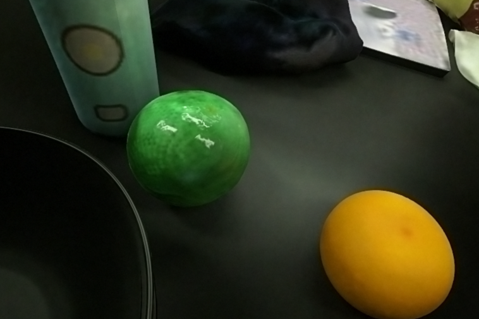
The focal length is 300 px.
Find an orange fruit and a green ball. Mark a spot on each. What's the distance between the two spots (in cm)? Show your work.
Orange fruit: pixel (358, 259), depth: about 16.2 cm
Green ball: pixel (164, 158), depth: about 16.7 cm
Offset in the image plane: about 12.1 cm
Depth offset = 16.7 - 16.2 = 0.5 cm
Distance = sqrt(offset in the image plane^2 + depth offset^2) = sqrt(12.1^2 + 0.5^2) = 12.1 cm
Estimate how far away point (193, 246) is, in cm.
20.2
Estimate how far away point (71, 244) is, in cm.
15.4
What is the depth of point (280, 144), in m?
0.272
